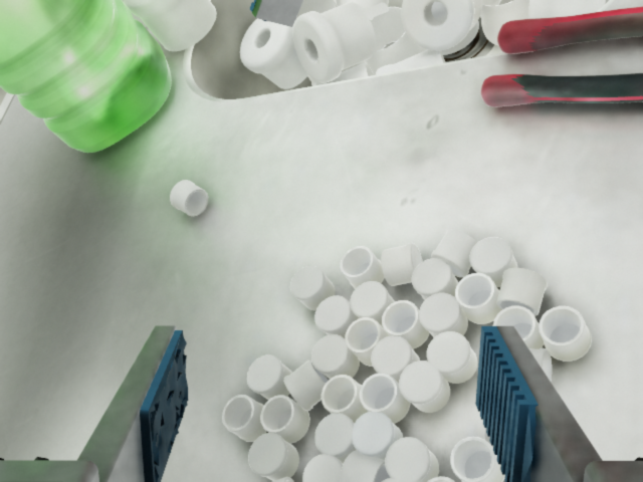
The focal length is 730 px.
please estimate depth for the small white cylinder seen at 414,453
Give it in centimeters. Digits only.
31.8
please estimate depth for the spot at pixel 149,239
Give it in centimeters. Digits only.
49.3
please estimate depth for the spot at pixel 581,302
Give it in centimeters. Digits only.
33.7
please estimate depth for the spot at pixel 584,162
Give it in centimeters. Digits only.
37.4
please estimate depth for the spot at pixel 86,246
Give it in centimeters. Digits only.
51.9
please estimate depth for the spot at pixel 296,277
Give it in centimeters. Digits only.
39.8
